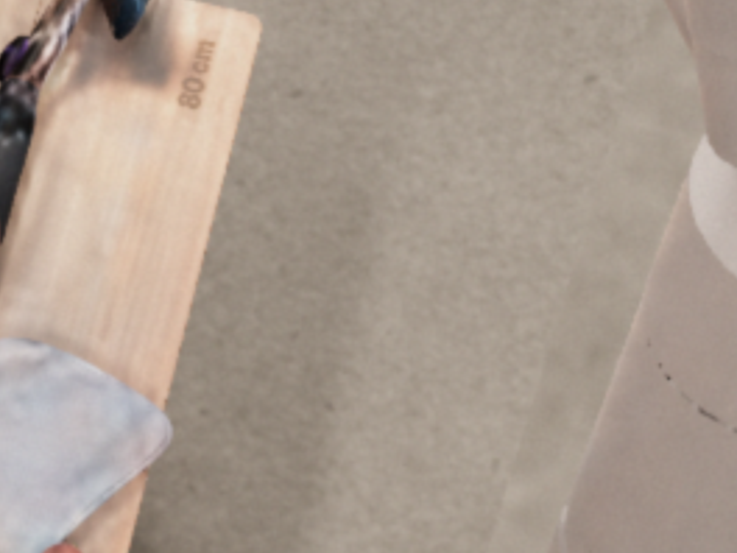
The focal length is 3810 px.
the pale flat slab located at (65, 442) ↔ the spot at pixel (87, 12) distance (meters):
0.33
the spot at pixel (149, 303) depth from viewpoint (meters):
2.36
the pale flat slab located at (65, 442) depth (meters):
2.29
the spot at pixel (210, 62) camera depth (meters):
2.47
